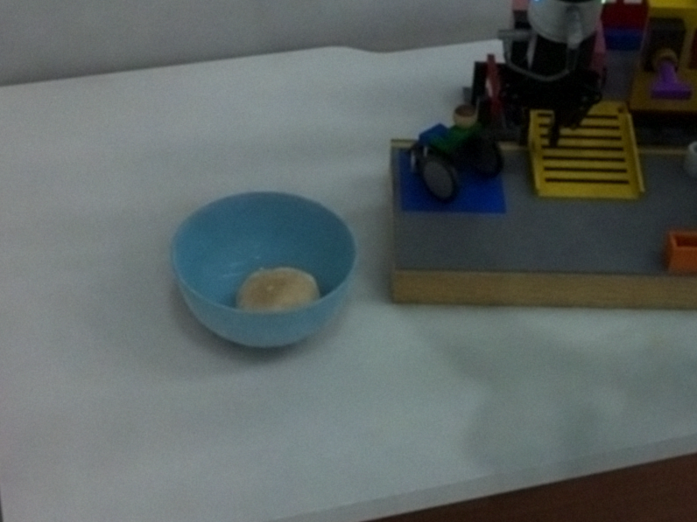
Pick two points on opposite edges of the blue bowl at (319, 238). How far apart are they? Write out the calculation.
Physical span ≈ 14.7 cm
Edges: (173, 269), (355, 269)
Span in the image = 355 - 173 = 182 px
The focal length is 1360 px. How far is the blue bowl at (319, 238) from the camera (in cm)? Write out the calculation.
Distance from the camera = focal length * physical span / span in the image = 1360 * 14.7 / 182 = 109.8 cm
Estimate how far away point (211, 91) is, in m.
1.38
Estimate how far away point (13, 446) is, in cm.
103.1
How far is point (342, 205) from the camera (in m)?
1.26
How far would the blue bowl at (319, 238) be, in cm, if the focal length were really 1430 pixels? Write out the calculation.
Distance from the camera = focal length * physical span / span in the image = 1430 * 14.7 / 182 = 115.5 cm
